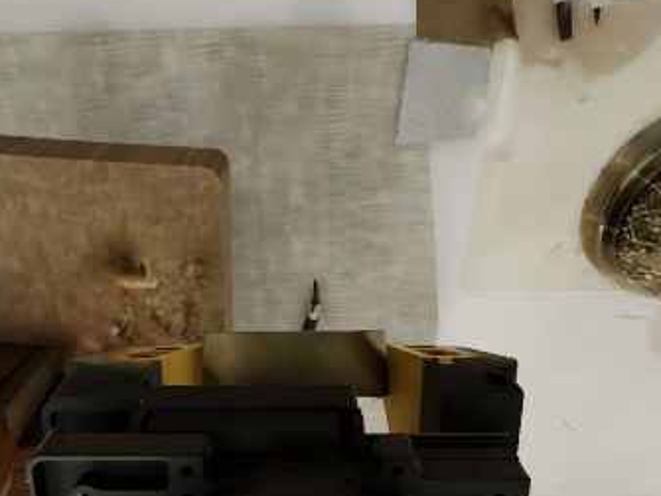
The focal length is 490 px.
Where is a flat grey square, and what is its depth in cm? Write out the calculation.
Pixel: (444, 111)
Edge pixels: (438, 142), (452, 43)
Size in pixels = √((452 - 438)² + (142 - 43)²) = 100 px
Actual size ≈ 9.5 cm
Distance from the camera = focal length × actual size / size in pixels = 490 × 9.5 / 100 = 46.5 cm
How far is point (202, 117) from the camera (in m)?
0.489
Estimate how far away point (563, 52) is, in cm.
46.2
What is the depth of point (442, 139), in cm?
50.2
